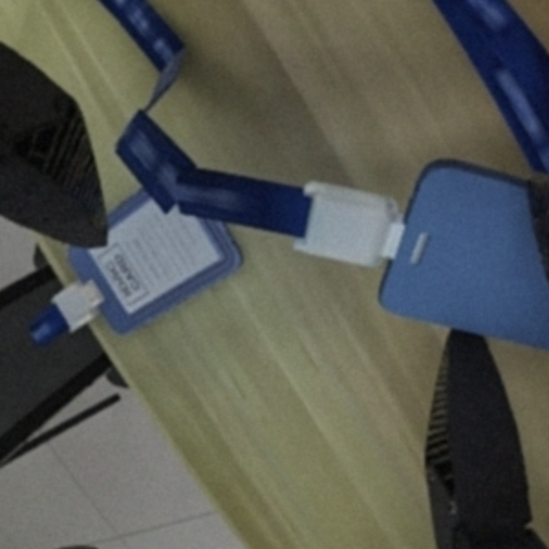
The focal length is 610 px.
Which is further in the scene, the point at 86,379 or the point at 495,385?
the point at 86,379

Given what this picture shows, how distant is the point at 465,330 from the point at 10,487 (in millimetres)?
1958

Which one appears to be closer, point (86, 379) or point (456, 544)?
point (456, 544)

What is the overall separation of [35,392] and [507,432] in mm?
514

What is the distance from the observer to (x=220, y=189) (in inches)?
7.81

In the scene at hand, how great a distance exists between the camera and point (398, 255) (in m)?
0.20

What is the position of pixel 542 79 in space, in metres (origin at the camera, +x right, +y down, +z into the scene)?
(0.116, -0.092, 0.247)

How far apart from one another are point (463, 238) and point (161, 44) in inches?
7.81

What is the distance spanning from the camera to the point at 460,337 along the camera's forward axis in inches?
8.51

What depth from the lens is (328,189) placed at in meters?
0.19

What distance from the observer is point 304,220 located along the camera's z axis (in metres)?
0.20

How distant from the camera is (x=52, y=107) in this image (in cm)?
13.9

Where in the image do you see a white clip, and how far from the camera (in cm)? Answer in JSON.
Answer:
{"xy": [357, 215], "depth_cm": 18.9}

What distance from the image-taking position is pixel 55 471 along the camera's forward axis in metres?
1.66

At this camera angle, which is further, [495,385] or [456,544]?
[495,385]

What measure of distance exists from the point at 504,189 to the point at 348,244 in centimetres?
5.4

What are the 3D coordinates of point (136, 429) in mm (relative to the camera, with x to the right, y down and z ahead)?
(-351, 379, 1465)

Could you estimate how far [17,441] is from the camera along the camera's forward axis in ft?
1.78
